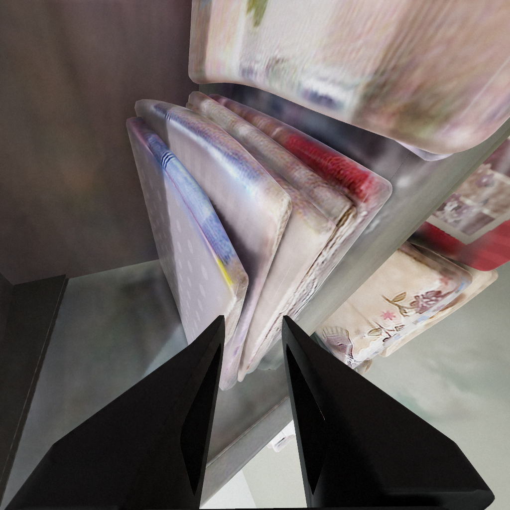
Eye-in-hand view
How should the TCP move vertically in its camera image, up or down, to point straight at the surface at (10,402)?
A: down B: up
A: down

How should the TCP move vertically in its camera image, up or down, to point straight at the surface at (10,413)?
A: up B: down
B: down

How should the TCP move vertically in its camera image, up or down, to point straight at the surface at (361,226)?
A: down B: up
B: up

Before grasping the surface at (361,226), does the gripper need to go left?
A: No B: Yes
A: No

